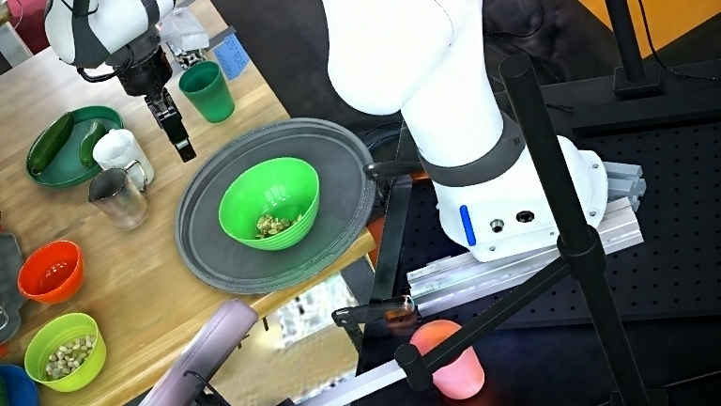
Let me know the depth of the lime green bowl seen at (65, 323). Use m. Digits only.
=> 1.80
How far does the bright green bowl seen at (262, 188) lie from the point of view of this shot in m? Digits only.
=> 1.84
Estimate the camera's range to the green vegetable seen at (38, 162). Use m. Digits only.
=> 2.10
Pixel (696, 234) is how far from the camera in m? Digits only.
=> 1.53
Determine the distance from pixel (233, 195) to pixel (360, 128). Use m. Digits only.
=> 1.28
